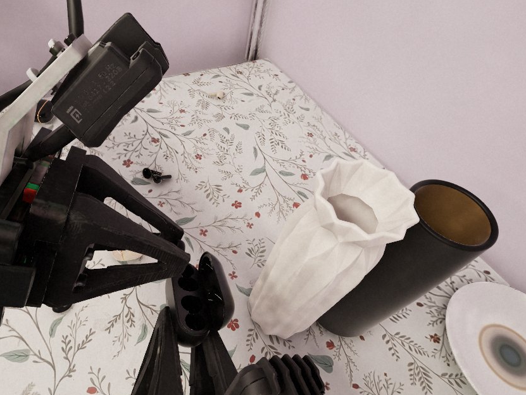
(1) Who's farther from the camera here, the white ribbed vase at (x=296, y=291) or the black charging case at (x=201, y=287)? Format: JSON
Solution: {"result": "white ribbed vase"}
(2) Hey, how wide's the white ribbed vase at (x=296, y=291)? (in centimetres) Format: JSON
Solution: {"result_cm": 7.6}
